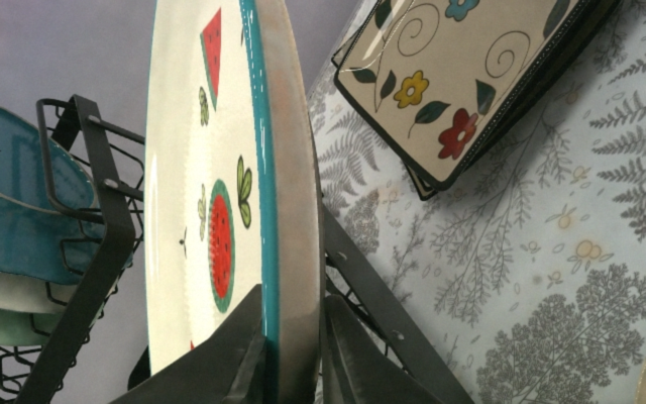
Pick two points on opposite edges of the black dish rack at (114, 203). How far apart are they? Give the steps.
True size ≈ 20.8 cm
Edge pixels: (57, 391), (98, 109)
Size in the image = √((98 − 57)² + (391 − 109)²) = 285 px
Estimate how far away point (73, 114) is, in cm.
52.3
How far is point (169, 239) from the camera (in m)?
0.288
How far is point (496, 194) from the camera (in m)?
0.483
